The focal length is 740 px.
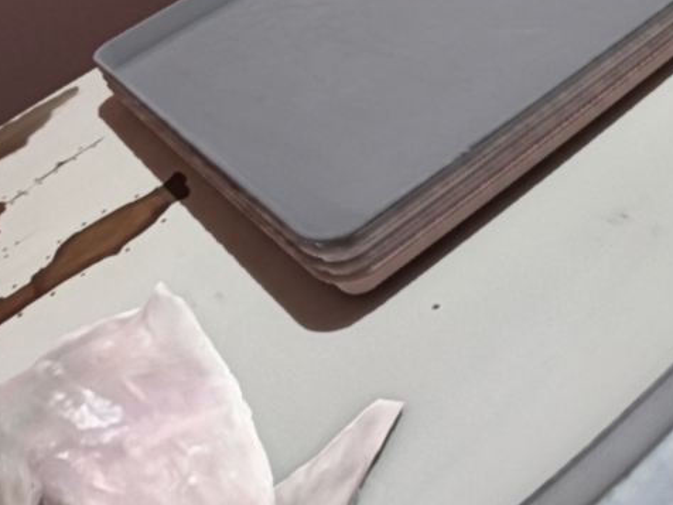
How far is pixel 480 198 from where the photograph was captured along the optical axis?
465mm

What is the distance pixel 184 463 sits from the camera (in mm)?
305

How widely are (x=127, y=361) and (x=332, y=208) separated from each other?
6.77 inches

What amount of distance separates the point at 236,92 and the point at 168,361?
1.024 feet

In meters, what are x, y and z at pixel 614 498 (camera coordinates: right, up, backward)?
(0.126, -0.113, -0.311)

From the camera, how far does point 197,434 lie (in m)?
0.32

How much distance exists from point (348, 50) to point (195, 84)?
14.5 cm

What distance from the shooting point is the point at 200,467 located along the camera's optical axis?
30.6 centimetres

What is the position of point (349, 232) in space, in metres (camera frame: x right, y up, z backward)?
(0.007, 0.011, -0.405)

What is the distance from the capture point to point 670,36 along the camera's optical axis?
20.14 inches

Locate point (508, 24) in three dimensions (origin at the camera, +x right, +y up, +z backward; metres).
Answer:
(0.139, 0.183, -0.570)

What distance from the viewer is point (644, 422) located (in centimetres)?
31.7

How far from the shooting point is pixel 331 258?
0.43 metres

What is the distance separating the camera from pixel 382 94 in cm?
54.7

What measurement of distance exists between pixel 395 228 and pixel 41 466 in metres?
0.24

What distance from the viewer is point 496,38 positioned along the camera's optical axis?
0.56 meters
